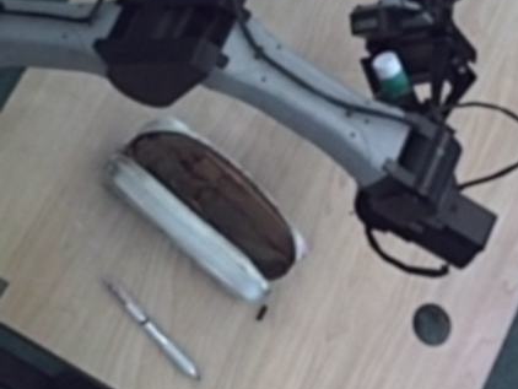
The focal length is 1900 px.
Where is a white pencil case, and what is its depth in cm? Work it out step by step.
Position in the image: (260, 233)
Opposite edges: (128, 140), (287, 273)
Apparent size = √((287 − 128)² + (273 − 140)²) = 207 px
Physical size ≈ 21.2 cm
Depth = focal length × physical size / apparent size = 1900 × 21.2 / 207 = 194.6 cm
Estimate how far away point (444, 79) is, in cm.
190.5
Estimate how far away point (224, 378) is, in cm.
197.7
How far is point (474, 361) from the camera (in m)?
2.125
